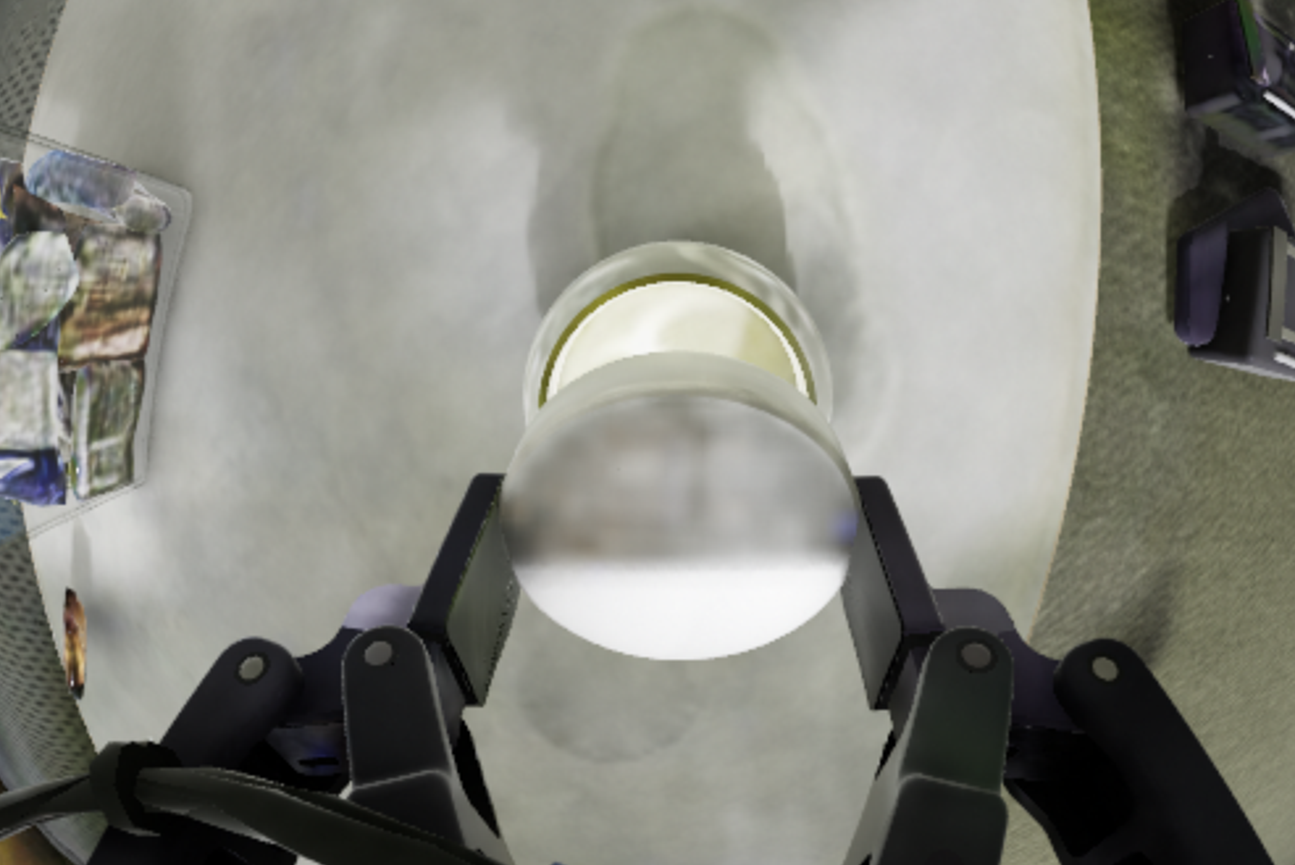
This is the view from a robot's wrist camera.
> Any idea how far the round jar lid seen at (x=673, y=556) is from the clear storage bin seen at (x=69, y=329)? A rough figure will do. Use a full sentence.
The segment joining the round jar lid seen at (x=673, y=556) and the clear storage bin seen at (x=69, y=329) has a length of 0.22 m.
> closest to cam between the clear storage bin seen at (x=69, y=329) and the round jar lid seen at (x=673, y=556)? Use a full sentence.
Of the two, the clear storage bin seen at (x=69, y=329) and the round jar lid seen at (x=673, y=556), the one nearest the camera is the round jar lid.
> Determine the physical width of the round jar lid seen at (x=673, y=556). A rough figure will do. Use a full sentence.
From the image, the width of the round jar lid seen at (x=673, y=556) is estimated at 0.06 m.
